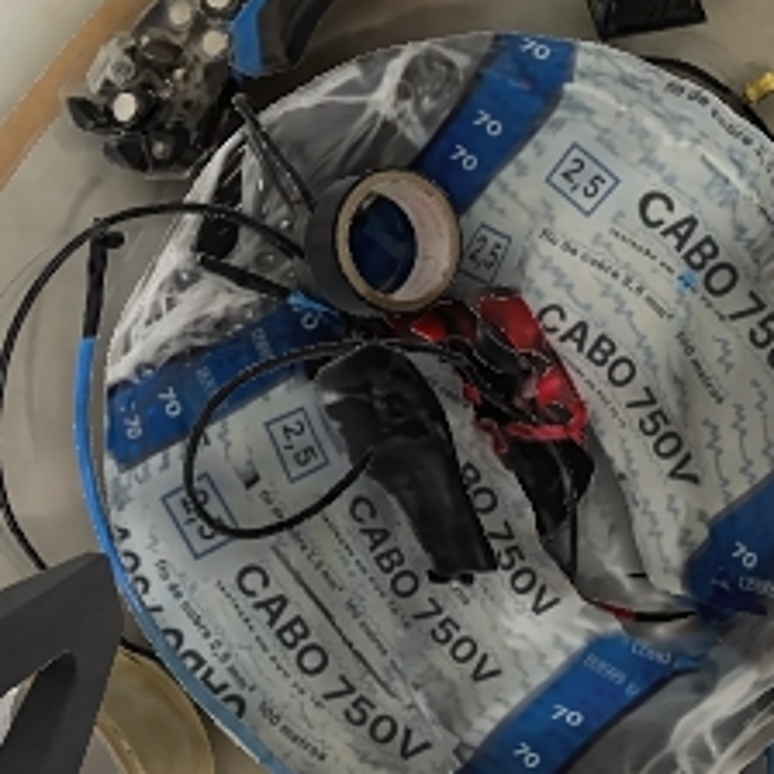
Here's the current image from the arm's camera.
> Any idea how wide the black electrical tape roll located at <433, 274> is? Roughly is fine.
~4 cm.
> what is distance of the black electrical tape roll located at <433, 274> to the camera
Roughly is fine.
~24 cm.
